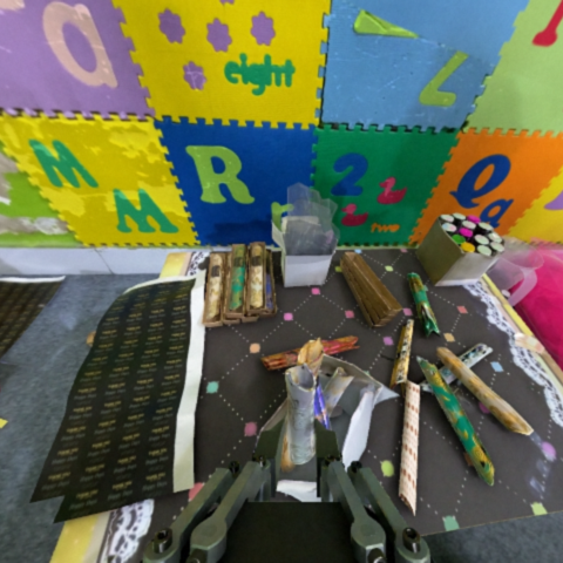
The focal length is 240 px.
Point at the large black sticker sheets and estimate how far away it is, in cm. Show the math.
Location: (142, 371)
Edge pixels: (110, 510), (127, 289)
Size in pixels = sqrt((127 - 110)**2 + (510 - 289)**2) = 222 px
Physical size ~ 27.1 cm
Distance from the camera = focal length * physical size / size in pixels = 240 * 27.1 / 222 = 29.3 cm
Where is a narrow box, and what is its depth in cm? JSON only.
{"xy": [204, 323], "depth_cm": 33.7}
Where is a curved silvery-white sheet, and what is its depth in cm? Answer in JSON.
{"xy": [293, 378], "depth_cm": 17.2}
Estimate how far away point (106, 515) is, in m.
0.221
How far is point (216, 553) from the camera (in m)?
0.076
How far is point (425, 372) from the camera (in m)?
0.305
